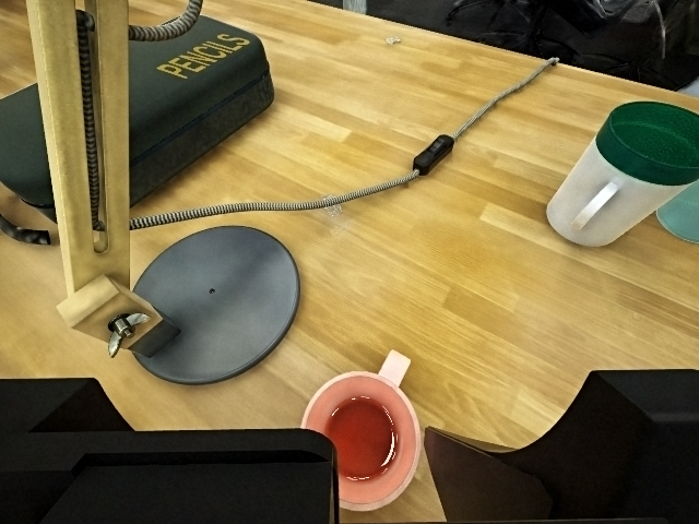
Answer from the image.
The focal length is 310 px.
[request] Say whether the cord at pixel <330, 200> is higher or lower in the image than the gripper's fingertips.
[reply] higher
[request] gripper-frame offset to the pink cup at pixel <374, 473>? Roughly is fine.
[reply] 2 cm to the right; 6 cm down; 2 cm forward
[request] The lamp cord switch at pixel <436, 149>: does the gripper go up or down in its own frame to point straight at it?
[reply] up
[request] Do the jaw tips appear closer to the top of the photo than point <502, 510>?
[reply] yes
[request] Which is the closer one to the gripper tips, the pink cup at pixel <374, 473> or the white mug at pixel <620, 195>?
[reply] the pink cup
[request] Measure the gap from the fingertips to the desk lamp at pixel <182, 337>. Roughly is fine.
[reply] 17 cm
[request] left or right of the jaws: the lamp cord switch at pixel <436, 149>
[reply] right
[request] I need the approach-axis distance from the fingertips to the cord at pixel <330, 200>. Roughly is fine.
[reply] 19 cm
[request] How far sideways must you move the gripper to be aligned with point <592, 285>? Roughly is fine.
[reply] 21 cm to the right
